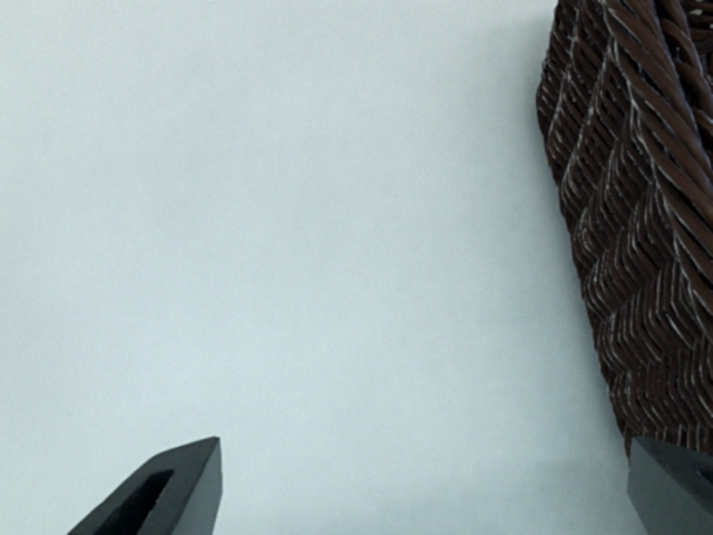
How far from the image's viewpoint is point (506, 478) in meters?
0.235

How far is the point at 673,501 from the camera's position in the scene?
8.6cm

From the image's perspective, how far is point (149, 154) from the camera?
25.6cm

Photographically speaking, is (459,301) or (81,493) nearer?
(81,493)

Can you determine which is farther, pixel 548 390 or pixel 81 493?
pixel 548 390

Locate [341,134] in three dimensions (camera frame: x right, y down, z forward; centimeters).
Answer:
(-0.6, -5.0, 26.8)

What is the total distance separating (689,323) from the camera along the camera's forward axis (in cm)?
17.6

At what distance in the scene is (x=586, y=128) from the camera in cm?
22.7

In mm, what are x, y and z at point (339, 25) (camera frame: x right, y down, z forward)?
(-7, -95, 283)

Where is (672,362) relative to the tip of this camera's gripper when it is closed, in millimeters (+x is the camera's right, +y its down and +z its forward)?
(76, -3, 97)

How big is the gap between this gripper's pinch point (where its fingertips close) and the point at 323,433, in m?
0.139

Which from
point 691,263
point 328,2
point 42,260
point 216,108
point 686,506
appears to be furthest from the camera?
point 328,2

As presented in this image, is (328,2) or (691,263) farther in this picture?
(328,2)

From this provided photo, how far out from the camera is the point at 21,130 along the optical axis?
0.253 m

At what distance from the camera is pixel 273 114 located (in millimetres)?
267

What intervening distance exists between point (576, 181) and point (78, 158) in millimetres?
174

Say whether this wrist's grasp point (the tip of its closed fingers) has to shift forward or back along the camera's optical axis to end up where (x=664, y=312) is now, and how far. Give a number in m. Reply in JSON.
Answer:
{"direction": "forward", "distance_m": 0.093}

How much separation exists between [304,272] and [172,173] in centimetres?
5.9

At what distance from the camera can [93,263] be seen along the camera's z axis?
241 millimetres

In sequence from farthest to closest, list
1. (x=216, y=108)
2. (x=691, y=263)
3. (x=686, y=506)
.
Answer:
(x=216, y=108) > (x=691, y=263) > (x=686, y=506)

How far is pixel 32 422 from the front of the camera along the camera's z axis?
0.223 metres

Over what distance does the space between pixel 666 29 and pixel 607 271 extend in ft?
0.260

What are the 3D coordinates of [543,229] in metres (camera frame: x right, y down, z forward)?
(0.069, -0.014, 0.265)

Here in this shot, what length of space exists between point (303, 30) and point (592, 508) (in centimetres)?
20.2

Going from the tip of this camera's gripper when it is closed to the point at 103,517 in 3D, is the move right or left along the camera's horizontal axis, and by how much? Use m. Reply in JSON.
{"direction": "left", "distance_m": 0.036}

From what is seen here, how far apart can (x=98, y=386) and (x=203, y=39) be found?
0.134 m

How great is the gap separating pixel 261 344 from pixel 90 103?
0.109 meters
